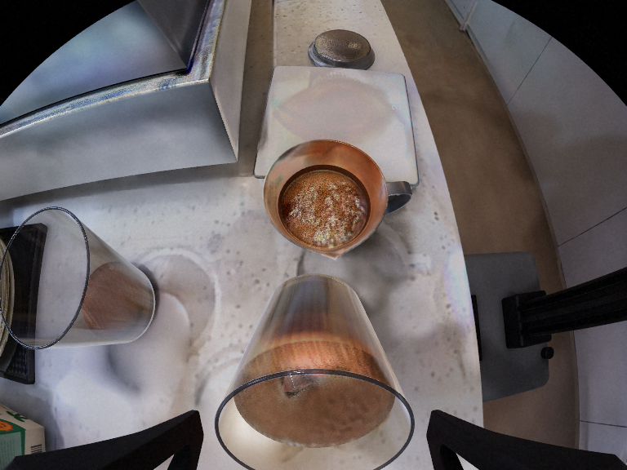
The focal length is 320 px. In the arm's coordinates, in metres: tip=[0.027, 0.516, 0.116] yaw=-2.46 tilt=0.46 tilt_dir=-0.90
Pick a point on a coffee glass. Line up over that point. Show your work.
Coffee glass: at (311, 391)
Spot straight below the gripper: (314, 417)
Gap right in the picture ≈ -0.001 m
Gap up in the picture ≈ 0.014 m
Picture right, in the arm's axes = (cos(yaw), sin(yaw)) = (cos(-2.46), sin(-2.46)) = (-0.777, -0.630)
Picture up, in the arm's axes = (-sin(yaw), cos(yaw)) = (0.630, -0.777)
Move = gap right × picture right + gap up × picture up = -0.001 × (-0.777, -0.630) + 0.014 × (0.630, -0.777) = (0.010, -0.010) m
Goal = tip + move = (0.027, 0.516) + (0.010, -0.010) = (0.037, 0.506) m
Distance to move = √(0.010² + (-0.010)²) = 0.014 m
Lined up before moving (within 0.02 m)? 0.014 < 0.02, so yes
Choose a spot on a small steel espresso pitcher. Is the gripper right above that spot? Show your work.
Small steel espresso pitcher: at (315, 195)
Spot straight below the gripper: (314, 417)
Gap right in the picture ≈ 0.001 m
Gap up in the picture ≈ 0.128 m
Picture right, in the arm's axes = (cos(yaw), sin(yaw)) = (cos(-2.46), sin(-2.46)) = (-0.777, -0.630)
Picture up, in the arm's axes = (-sin(yaw), cos(yaw)) = (0.630, -0.777)
Move = gap right × picture right + gap up × picture up = 0.001 × (-0.777, -0.630) + 0.128 × (0.630, -0.777) = (0.080, -0.100) m
Goal = tip + move = (0.027, 0.516) + (0.080, -0.100) = (0.107, 0.416) m
Distance to move = √(0.080² + (-0.100)²) = 0.128 m
Lined up (within 0.02 m)? 0.128 ≥ 0.02, so no
